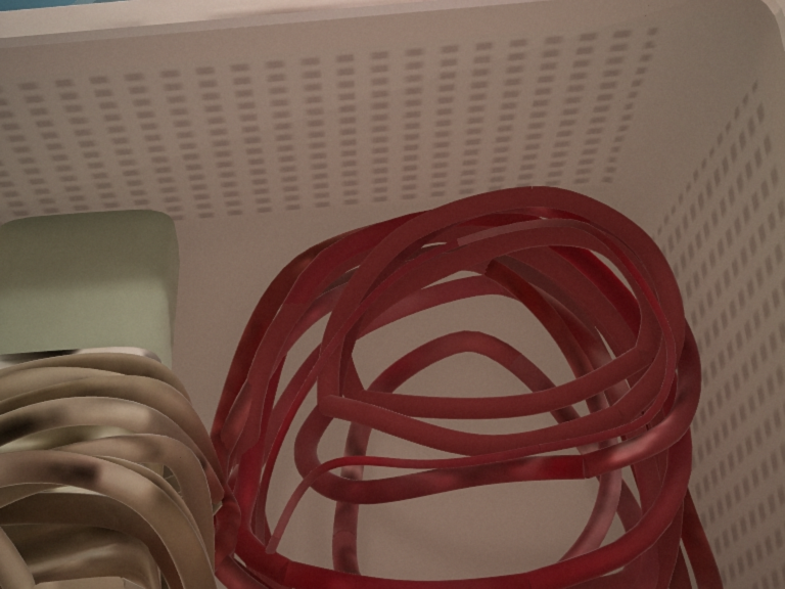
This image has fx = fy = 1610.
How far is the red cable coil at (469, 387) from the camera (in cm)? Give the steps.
Physical size ≈ 13.8 cm
Opposite edges: (222, 387), (700, 387)
Size in pixels = 700 - 222 = 478 px
Depth = focal length · physical size / size in pixels = 1610 · 13.8 / 478 = 46.5 cm
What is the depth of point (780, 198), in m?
0.41
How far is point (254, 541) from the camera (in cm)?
40.8
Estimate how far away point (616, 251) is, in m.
0.47
